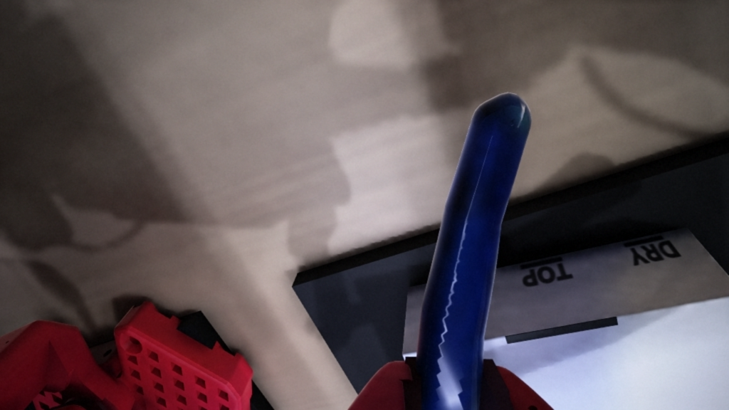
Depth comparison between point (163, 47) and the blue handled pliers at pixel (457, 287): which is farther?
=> point (163, 47)
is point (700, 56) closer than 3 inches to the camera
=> no
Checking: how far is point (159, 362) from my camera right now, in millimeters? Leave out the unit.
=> 201
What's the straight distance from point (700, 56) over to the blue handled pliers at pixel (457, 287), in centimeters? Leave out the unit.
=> 10.9
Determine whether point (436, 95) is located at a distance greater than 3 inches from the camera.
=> yes
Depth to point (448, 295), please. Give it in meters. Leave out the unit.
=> 0.090
